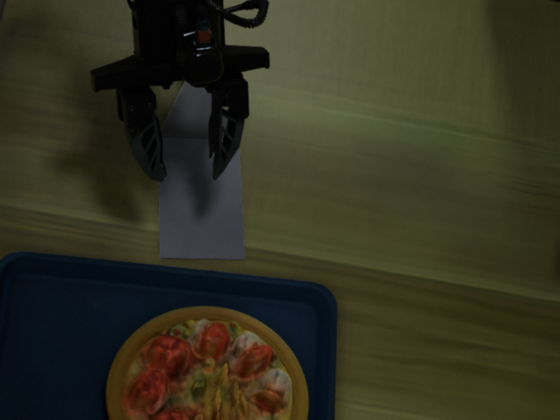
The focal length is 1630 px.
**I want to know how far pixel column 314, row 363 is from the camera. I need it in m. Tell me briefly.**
I'd estimate 1.41 m.

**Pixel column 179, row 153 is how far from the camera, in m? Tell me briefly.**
About 1.51 m.

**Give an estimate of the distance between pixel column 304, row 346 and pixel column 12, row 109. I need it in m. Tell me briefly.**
0.36 m or so.

